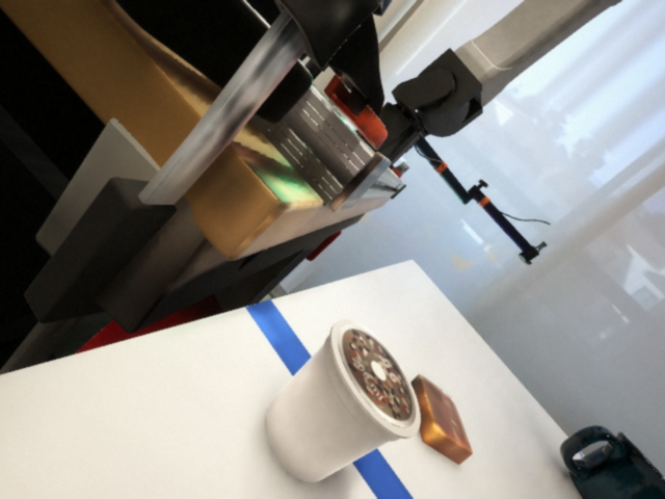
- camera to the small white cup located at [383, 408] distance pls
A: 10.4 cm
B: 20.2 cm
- A: 10.4 cm
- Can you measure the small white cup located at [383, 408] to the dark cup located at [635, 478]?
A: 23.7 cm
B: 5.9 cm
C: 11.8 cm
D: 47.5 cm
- D: 47.5 cm
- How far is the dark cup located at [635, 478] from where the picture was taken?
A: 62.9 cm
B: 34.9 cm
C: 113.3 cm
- B: 34.9 cm
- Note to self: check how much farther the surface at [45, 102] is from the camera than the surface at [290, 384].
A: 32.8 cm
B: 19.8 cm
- A: 32.8 cm
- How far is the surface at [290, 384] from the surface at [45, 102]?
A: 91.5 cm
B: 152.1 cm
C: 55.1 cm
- C: 55.1 cm
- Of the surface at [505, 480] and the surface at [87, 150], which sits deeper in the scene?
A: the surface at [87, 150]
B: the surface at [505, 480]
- A: the surface at [87, 150]
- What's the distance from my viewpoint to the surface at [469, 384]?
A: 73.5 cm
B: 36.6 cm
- B: 36.6 cm
